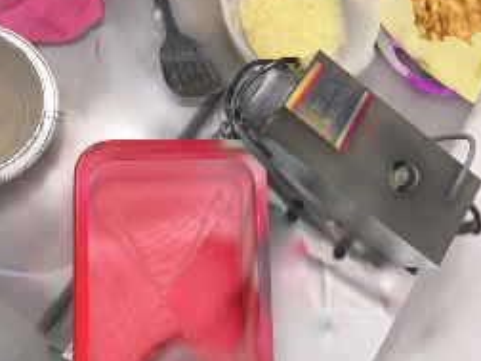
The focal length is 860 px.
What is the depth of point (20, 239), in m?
1.226
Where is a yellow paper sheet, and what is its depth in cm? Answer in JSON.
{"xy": [474, 73], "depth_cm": 159.3}
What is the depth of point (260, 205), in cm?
105.6
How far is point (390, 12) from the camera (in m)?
1.548
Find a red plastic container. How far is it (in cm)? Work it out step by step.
Pixel: (144, 297)
Edge pixels: (73, 284), (271, 284)
Size in the image = 271 − 73 = 198 px
Physical size ≈ 22.8 cm
Distance = focal length × physical size ÷ size in the image = 860 × 22.8 ÷ 198 = 99.0 cm
